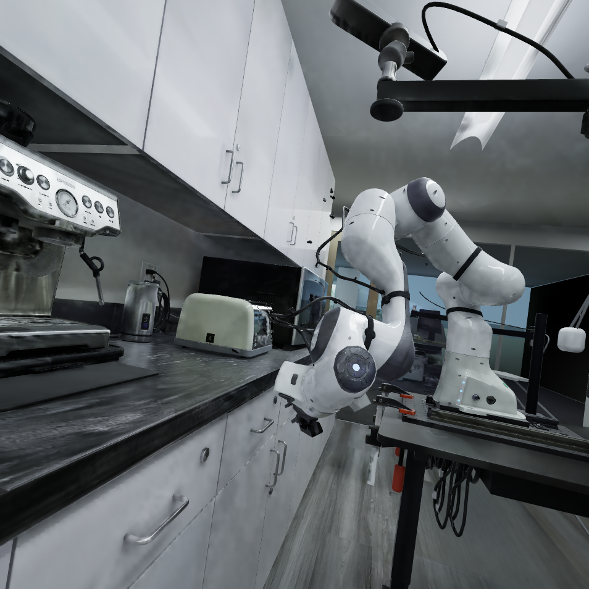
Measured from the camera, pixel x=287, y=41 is 1546 millimeters away.
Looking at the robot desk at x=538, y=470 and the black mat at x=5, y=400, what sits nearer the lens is the black mat.
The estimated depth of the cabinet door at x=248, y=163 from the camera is 1304 millimeters.
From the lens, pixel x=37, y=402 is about 431 millimeters away.
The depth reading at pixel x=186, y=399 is 545 millimeters.
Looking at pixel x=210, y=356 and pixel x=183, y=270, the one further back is pixel x=183, y=270.
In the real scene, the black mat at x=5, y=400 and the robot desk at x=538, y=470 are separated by 888 millimeters, point to point.
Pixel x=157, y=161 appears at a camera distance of 809 millimeters.
